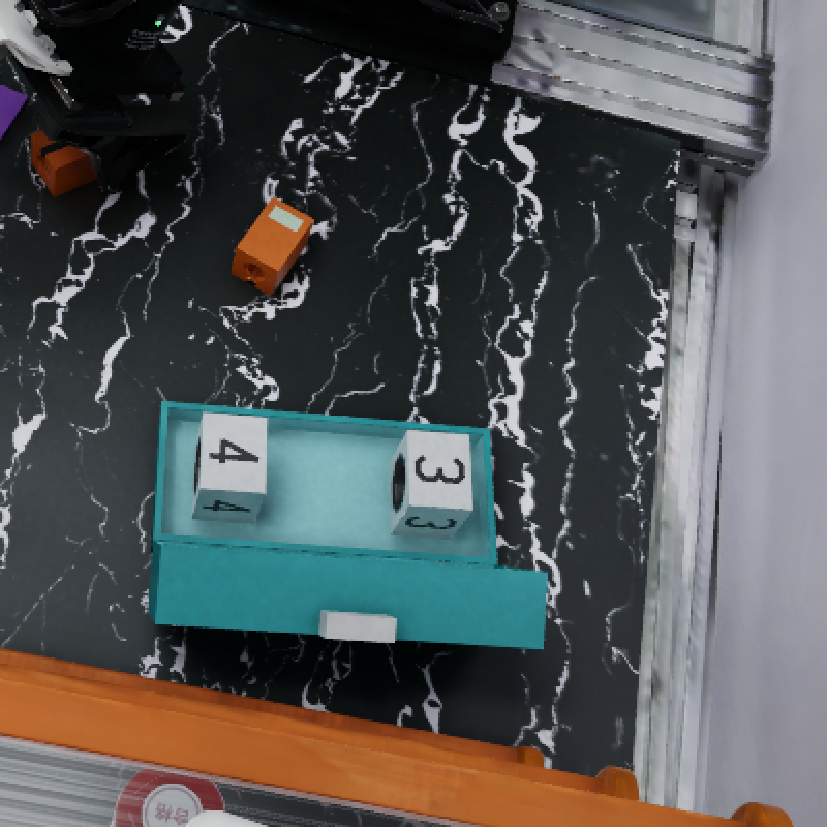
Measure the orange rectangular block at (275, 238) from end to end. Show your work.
True size ≈ 6.5 cm
Opposite edges: (246, 282), (302, 200)
Size in pixels = √((302 − 246)² + (282 − 200)²) = 99 px
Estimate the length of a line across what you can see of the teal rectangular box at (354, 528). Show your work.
True size ≈ 19.9 cm
Opposite edges: (153, 511), (496, 540)
Size in pixels = √((496 − 153)² + (540 − 511)²) = 344 px
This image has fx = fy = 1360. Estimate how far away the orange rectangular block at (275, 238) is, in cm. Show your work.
Distance = focal length × true size ÷ size in pixels = 1360 × 6.5 ÷ 99 = 89.3 cm
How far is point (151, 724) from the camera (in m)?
0.434
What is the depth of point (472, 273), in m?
0.887
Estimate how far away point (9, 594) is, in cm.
74.9
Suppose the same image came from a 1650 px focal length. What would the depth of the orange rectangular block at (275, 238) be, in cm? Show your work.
Distance = focal length × true size ÷ size in pixels = 1650 × 6.5 ÷ 99 = 108.3 cm
